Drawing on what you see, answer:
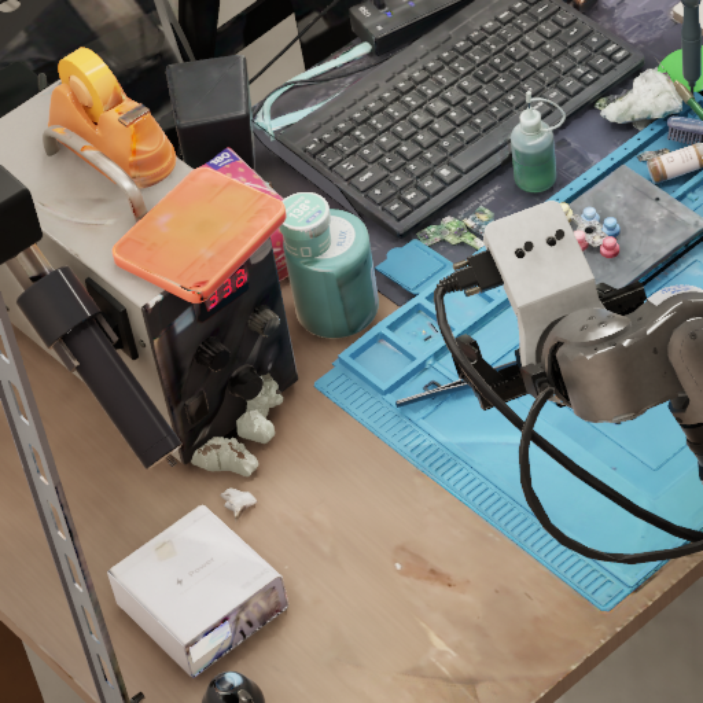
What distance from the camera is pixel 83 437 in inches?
70.30

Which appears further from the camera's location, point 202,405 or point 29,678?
point 29,678

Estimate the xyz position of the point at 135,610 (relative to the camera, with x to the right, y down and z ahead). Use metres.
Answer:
(-0.144, 0.172, 1.648)

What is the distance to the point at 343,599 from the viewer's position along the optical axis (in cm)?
166.1

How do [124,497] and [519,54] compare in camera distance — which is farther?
[519,54]

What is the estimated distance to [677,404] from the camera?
142.1 centimetres

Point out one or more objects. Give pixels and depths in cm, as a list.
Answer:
- black heat gun (153, 444): 163.5 cm
- orange tray (198, 249): 164.4 cm
- white box (197, 600): 162.5 cm
- green dropper bottle (537, 165): 187.2 cm

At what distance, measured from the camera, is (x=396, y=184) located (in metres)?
1.899

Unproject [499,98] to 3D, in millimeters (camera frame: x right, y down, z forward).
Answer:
(116, -200, 1951)

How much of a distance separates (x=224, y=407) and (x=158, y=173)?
0.565 feet

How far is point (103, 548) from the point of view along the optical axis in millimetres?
1714

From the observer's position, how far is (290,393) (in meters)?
1.791

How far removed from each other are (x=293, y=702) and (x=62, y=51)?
3.644ft

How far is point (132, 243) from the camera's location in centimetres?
165.4

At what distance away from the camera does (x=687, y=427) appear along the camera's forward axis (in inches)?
55.04

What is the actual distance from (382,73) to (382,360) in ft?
0.962

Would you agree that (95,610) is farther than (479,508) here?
No

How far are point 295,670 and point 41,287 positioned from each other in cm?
30.3
